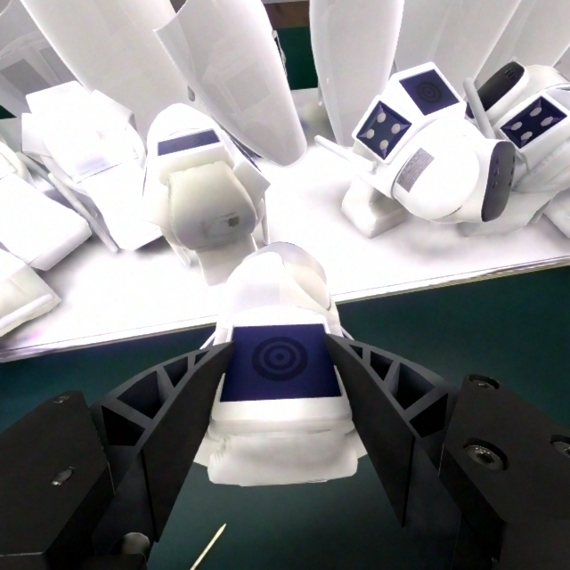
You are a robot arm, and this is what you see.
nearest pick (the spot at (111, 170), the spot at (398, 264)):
The spot at (111, 170)
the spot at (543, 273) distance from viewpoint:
14 inches
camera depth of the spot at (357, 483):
10 inches
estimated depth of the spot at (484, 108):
11 inches
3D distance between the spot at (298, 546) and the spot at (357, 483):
3 inches
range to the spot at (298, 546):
9 inches
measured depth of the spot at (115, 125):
11 inches
